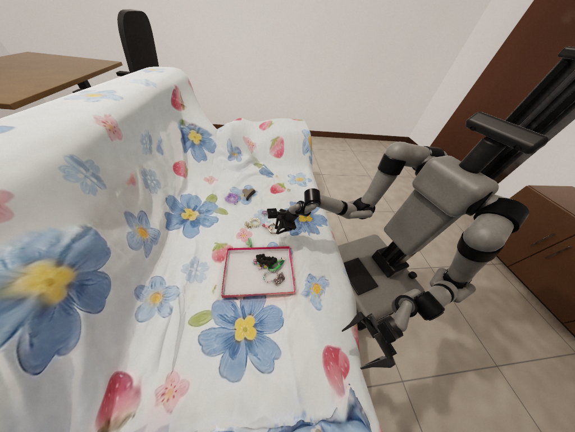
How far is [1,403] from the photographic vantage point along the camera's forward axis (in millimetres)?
277

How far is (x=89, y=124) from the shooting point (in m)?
0.517

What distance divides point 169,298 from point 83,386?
0.269 metres

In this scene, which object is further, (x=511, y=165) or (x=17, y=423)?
(x=511, y=165)

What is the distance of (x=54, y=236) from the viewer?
392mm

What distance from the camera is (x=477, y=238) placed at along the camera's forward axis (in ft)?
1.657

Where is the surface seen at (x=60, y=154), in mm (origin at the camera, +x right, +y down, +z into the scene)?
(-533, -145, 432)

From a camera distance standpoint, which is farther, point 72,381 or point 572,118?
point 572,118

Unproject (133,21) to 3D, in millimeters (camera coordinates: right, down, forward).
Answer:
(-1022, -1286, 1218)

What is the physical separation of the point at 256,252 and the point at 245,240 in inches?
3.61

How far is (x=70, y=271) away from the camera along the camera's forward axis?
39.6 centimetres

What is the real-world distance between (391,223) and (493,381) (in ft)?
3.490

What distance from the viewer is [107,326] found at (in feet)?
1.561

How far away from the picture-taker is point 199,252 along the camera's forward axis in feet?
2.682

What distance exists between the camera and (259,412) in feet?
1.687

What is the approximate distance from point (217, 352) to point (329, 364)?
1.194ft

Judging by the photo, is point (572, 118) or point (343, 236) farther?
point (343, 236)
